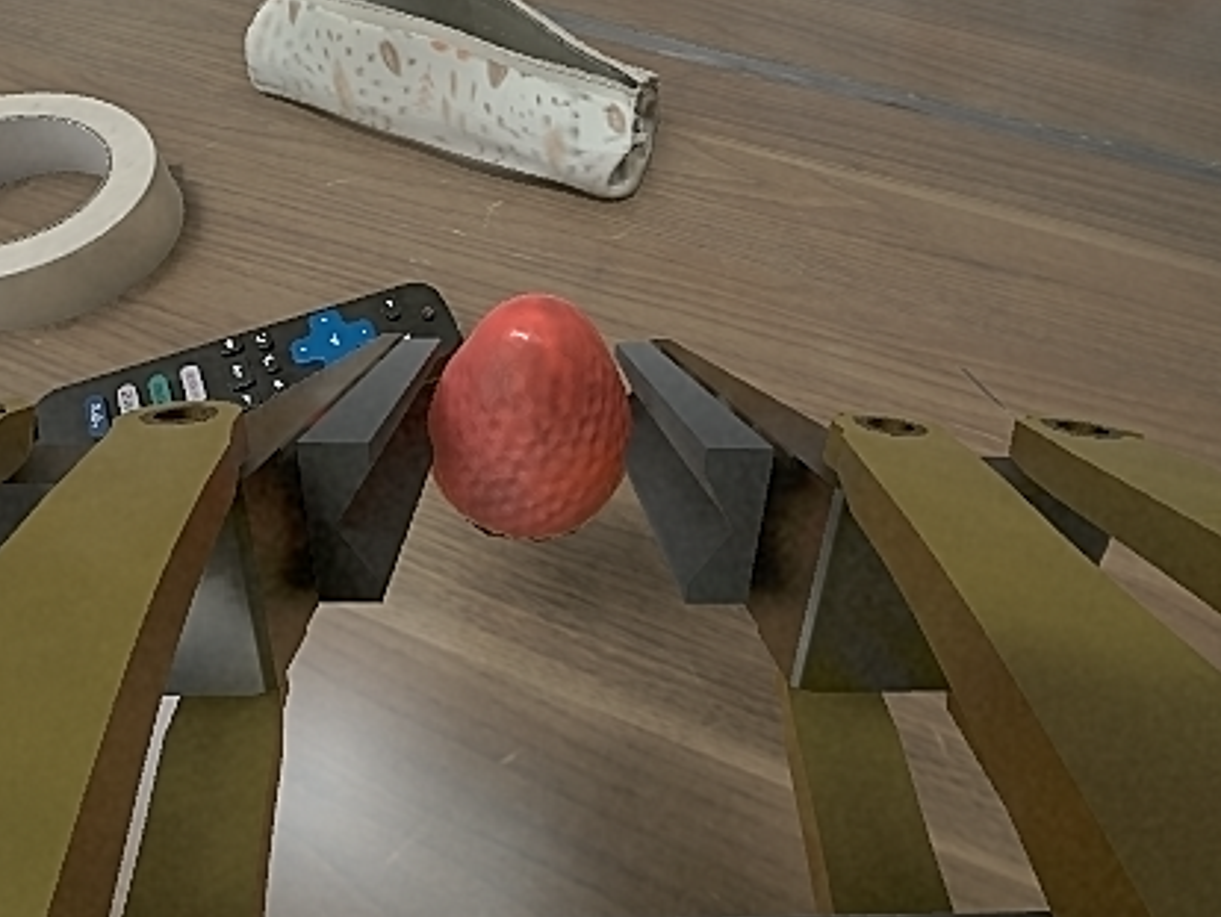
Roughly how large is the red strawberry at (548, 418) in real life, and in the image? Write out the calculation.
Actual size ≈ 3.8 cm
Edge pixels: (428, 418), (630, 418)
Size in the image = 630 − 428 = 202 px
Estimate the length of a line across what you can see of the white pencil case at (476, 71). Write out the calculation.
Actual size ≈ 20.0 cm
Edge pixels: (263, 0), (657, 131)
Size in the image = √((657 − 263)² + (131 − 0)²) = 415 px
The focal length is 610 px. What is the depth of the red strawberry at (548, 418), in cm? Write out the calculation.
Depth = focal length × actual size ÷ size in the image = 610 × 3.8 ÷ 202 = 11.5 cm
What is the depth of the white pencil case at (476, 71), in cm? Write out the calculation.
Depth = focal length × actual size ÷ size in the image = 610 × 20.0 ÷ 415 = 29.4 cm
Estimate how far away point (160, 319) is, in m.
0.238
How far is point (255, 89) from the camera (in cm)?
31.3
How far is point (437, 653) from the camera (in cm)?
18.2
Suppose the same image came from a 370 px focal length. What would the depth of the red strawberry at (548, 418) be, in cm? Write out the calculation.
Depth = focal length × actual size ÷ size in the image = 370 × 3.8 ÷ 202 = 7.0 cm
